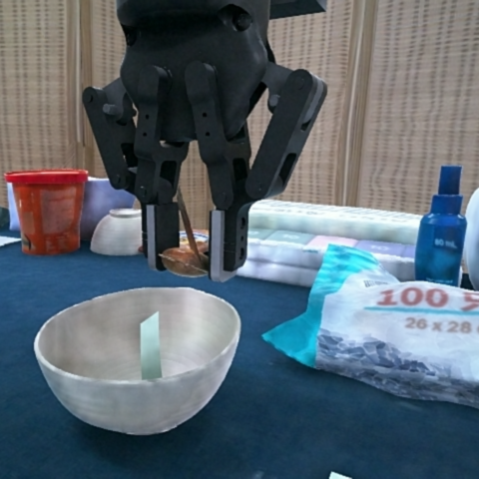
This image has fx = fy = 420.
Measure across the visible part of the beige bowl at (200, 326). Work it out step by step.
Actual span: about 10.0 cm
Edges: (37, 361), (231, 361)
Span in the image = 231 - 37 = 194 px
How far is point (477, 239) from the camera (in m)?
0.43
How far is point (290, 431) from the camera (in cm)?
25.0
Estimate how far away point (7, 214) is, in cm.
82.0
